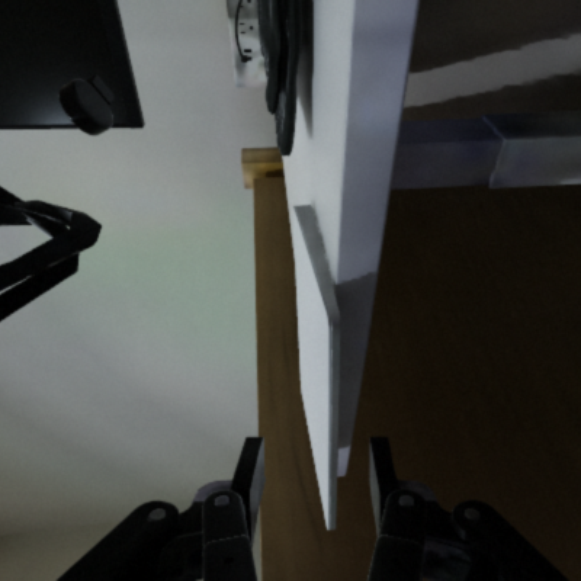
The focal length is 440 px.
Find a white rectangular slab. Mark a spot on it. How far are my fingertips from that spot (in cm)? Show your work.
Where the fingertips would meet: pixel (316, 456), depth ≈ 18.4 cm
White rectangular slab: pixel (328, 360), depth ≈ 18.1 cm
Ahead = object depth - fingertip depth = 18.1 - 18.4 = -0.3 cm
Right of the fingertips ≈ 0.5 cm
Down from the fingertips ≈ -4.0 cm
Distance = √(ahead² + right² + down²) = √((-0.3)² + 0.5² + (-4.0)²) = 4.0 cm
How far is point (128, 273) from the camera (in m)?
1.152
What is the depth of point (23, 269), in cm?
6.2
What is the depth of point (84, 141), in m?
0.890
